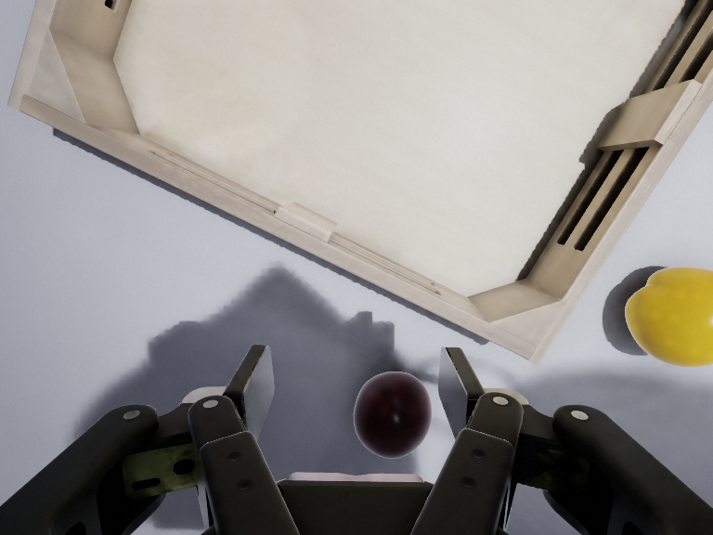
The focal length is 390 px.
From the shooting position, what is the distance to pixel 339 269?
25.9cm

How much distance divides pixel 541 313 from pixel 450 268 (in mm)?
63

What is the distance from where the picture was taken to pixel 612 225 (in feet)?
0.645

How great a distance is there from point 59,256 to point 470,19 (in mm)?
295

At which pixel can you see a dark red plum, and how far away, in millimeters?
[396, 411], 230 millimeters

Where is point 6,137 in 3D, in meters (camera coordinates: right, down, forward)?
(-0.218, -0.082, 0.246)

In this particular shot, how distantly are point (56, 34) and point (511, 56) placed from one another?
0.234 m

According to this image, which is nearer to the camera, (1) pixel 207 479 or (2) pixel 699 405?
(1) pixel 207 479

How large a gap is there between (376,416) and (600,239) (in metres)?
0.155

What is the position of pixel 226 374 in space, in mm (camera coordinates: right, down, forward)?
(-92, 76, 278)

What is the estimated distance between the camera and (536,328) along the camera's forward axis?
0.685 ft

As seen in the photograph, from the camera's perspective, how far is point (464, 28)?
222 mm

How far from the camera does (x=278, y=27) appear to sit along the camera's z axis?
224 millimetres

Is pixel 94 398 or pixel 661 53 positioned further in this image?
pixel 94 398

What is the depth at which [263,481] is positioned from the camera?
0.077 metres

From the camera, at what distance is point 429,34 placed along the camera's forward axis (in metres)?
0.223

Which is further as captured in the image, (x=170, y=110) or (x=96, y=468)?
(x=170, y=110)

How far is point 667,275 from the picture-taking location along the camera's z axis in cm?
23.0
